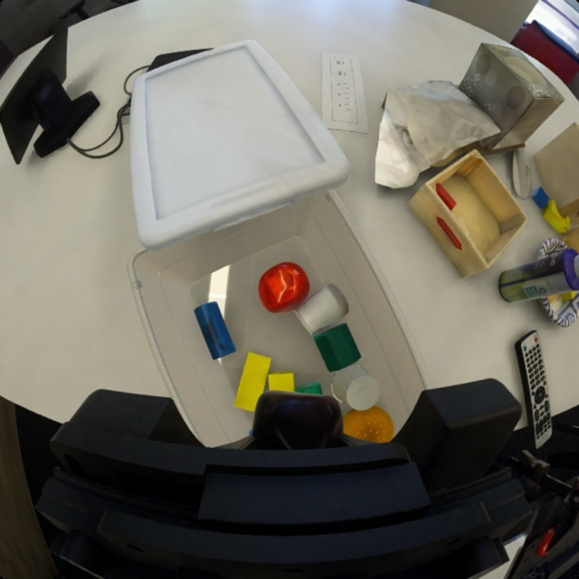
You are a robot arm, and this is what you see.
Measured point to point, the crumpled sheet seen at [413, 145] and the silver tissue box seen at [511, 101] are 168 millimeters apart.
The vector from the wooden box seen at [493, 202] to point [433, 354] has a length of 251 millimeters.
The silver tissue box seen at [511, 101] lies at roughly 233 millimeters from the camera.
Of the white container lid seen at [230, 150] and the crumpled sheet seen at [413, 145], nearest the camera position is the white container lid.
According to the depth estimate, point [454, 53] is 431 millimeters from the camera.
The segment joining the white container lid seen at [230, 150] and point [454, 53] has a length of 672 millimeters.
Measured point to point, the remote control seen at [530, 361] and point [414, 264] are 247 millimeters apart.
